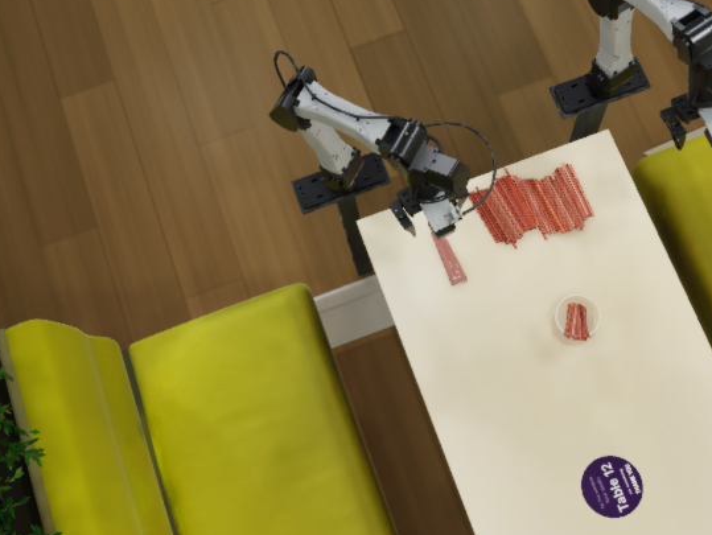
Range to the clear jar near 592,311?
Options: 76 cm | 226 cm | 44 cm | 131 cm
226 cm
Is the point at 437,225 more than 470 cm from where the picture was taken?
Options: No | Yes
No
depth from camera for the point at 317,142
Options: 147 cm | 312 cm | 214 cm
214 cm
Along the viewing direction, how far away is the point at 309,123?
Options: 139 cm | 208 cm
208 cm
